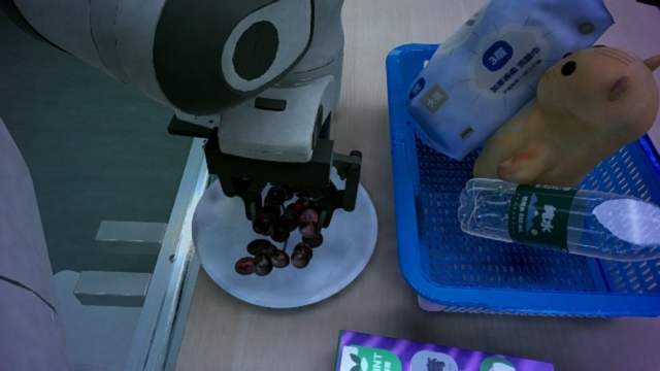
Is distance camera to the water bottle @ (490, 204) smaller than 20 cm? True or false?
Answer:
False
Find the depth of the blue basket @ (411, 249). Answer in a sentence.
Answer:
Seen from the camera, the blue basket @ (411, 249) lies at a depth of 42.0 cm.
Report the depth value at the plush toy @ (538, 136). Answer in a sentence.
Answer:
The distance from the camera to the plush toy @ (538, 136) comes out to 49.3 cm.
